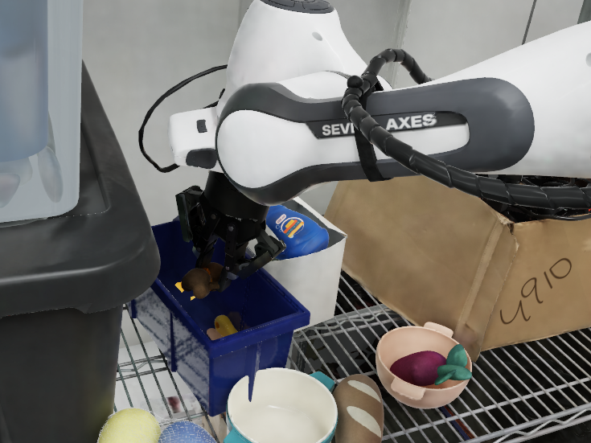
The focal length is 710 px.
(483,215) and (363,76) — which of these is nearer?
(363,76)

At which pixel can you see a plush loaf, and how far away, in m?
(353, 427), 0.787 m

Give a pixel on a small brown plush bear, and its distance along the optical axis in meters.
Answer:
(190, 283), 0.821 meters

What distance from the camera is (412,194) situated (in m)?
1.05

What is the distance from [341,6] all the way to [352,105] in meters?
1.38

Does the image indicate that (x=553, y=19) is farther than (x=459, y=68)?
No

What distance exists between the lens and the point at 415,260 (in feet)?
3.39

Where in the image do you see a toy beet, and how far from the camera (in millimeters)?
[410,367], 903 millimeters

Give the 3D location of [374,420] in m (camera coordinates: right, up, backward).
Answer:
(0.087, -0.221, -0.792)

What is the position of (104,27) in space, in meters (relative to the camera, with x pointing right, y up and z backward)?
(-0.414, 0.419, -1.528)

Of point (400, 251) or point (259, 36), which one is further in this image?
point (400, 251)

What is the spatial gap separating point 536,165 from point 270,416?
1.664 feet

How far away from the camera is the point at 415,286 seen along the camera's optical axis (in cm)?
103.6

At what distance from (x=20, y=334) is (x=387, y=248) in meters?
0.59

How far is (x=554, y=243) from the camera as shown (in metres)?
0.95

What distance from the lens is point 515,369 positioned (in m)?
1.49

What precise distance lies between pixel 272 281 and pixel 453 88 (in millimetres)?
456

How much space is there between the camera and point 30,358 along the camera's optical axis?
0.65 m

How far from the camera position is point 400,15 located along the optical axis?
186.3 centimetres

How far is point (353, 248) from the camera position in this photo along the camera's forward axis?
1.14m

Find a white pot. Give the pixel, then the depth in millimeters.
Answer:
(284, 432), 839 millimeters
